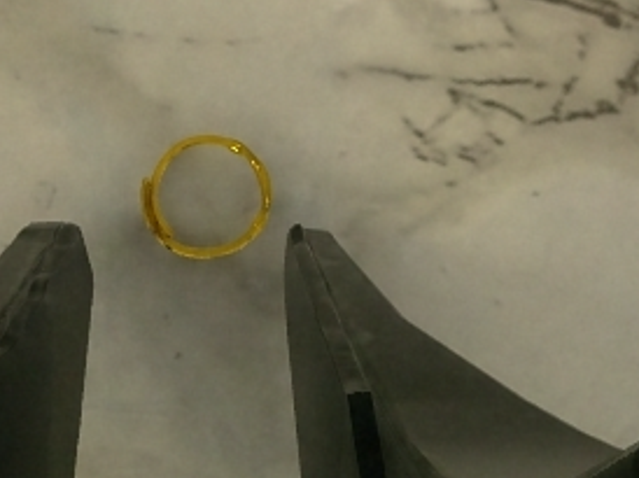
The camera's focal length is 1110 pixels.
What's the camera depth reading for the gold ring near column 260, row 171? Measure in m. Leave out the unit.
0.164
Quick sanity check: the spot at column 481, row 353 more than 0.09 m out from the camera? (yes/no)
yes
For the log: distance between the gold ring near column 260, row 171 and the spot at column 451, row 271? Measure in m. Leave out the unit.
0.035
the depth at the spot at column 292, row 73? Measure in m. Leave out the unit.
0.164
Quick check: how far is the spot at column 75, row 66 from the spot at column 262, row 318? Measure in m. Leave out the unit.
0.049
Please tell me the depth of the spot at column 451, row 271 as seen from the camera. Measure in m. Leave out the unit.
0.176
